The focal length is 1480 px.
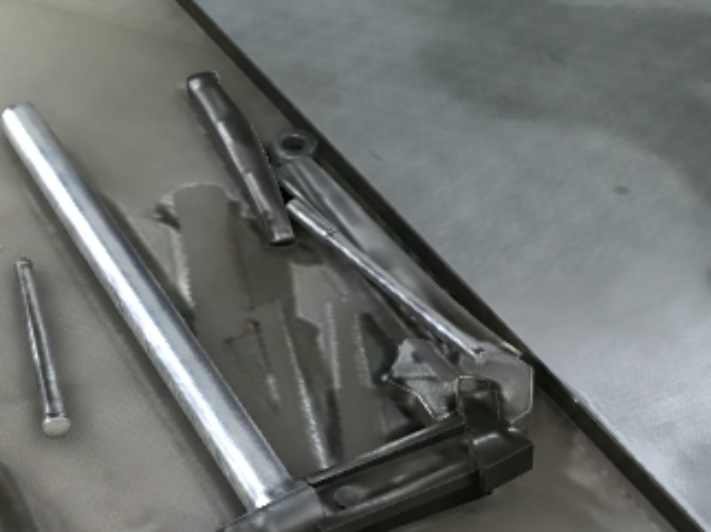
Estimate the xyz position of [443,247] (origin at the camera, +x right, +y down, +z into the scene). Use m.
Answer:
(0.046, -0.010, 0.799)

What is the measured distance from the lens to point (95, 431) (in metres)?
0.719

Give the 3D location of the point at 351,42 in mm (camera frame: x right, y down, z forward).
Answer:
(-3, -140, 938)

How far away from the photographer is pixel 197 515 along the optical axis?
0.682 metres

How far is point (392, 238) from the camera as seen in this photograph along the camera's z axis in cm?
82.7

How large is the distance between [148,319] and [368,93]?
0.234 meters

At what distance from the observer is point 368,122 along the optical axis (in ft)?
2.882

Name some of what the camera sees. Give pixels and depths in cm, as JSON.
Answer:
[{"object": "thin metal rod", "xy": [56, 418], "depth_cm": 70.5}]

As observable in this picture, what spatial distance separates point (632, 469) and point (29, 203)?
1.222 ft

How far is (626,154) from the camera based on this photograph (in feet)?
2.815

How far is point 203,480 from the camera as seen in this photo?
69.8 cm

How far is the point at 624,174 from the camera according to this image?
2.772 ft

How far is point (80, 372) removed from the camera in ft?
2.453

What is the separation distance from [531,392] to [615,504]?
6.7 cm
